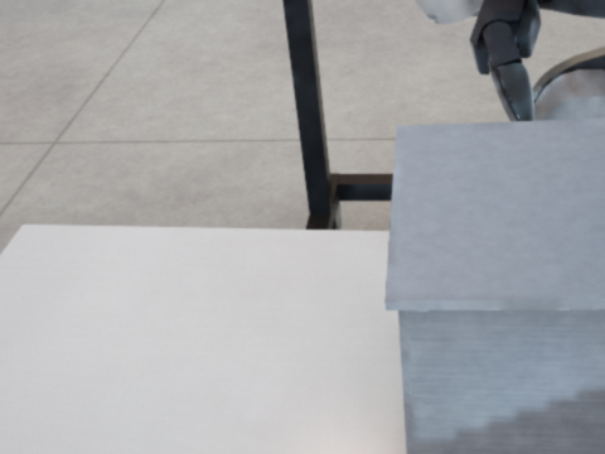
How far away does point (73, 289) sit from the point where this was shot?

0.502 metres from the camera.

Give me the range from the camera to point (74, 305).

It's about 0.490 metres away.

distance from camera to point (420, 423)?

0.324 metres or so.

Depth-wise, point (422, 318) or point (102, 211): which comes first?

Point (422, 318) is nearer the lens.

